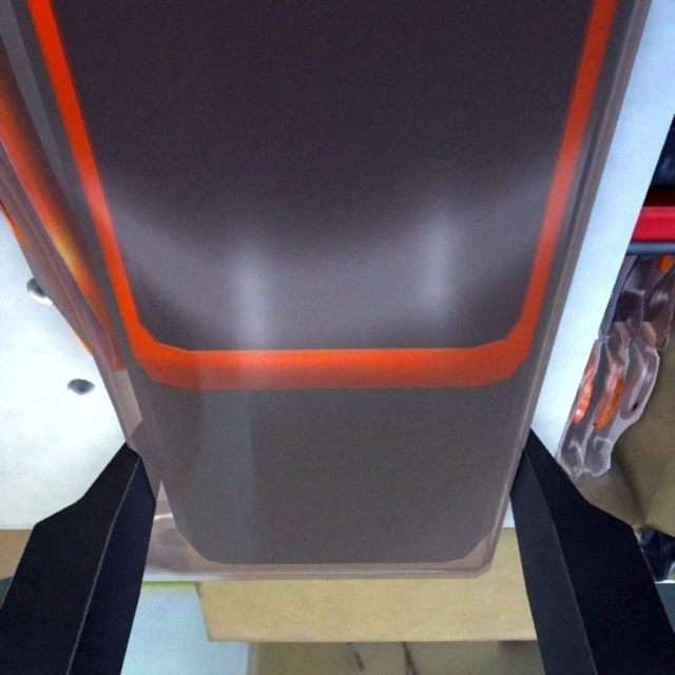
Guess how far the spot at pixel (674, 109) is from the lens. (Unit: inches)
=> 3.6 in
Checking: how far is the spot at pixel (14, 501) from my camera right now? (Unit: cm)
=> 15.4 cm
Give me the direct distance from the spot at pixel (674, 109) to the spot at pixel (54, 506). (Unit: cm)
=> 15.3 cm
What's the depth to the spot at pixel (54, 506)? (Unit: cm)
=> 15.6 cm
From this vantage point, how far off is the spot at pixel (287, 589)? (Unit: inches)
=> 22.5 in
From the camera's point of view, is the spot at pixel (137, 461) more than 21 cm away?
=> No
